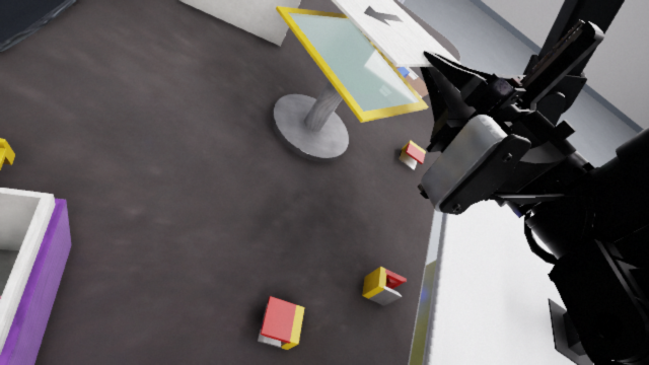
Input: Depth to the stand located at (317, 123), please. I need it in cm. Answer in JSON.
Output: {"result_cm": 38.0}
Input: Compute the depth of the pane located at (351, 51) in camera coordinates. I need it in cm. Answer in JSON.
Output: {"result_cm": 33.7}
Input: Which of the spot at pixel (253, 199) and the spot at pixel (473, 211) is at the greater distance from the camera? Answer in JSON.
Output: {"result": "spot at pixel (473, 211)"}
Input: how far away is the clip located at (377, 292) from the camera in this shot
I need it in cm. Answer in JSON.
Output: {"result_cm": 29.8}
